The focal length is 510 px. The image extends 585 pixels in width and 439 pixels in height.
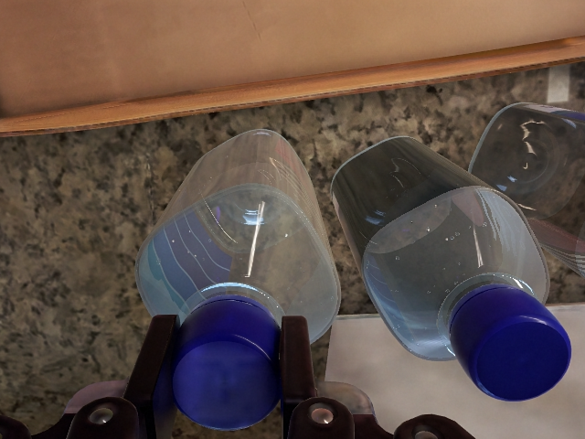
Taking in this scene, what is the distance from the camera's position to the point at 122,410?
9.6 cm

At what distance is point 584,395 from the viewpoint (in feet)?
0.726

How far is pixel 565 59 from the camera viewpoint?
254 mm

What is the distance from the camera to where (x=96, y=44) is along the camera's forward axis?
0.921 feet

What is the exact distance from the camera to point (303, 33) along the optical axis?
0.928ft

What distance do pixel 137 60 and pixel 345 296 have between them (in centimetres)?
19.5

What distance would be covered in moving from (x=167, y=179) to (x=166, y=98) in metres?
0.052

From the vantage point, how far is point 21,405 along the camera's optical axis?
1.174ft

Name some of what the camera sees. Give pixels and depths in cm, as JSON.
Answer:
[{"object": "water bottle", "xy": [396, 240], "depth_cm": 18.5}]

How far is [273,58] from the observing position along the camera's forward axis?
0.287 m

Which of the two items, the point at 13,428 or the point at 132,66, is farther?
the point at 132,66

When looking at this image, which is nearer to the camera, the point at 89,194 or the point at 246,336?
the point at 246,336

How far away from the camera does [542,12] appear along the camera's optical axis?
0.284 metres

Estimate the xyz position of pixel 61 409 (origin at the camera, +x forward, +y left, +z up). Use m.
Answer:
(0.360, 0.166, -0.136)

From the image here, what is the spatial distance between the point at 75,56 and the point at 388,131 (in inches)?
7.27

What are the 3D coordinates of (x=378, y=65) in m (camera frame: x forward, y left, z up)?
(0.290, -0.049, 0.087)

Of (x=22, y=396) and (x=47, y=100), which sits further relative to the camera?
(x=22, y=396)

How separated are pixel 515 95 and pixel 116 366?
12.22 inches
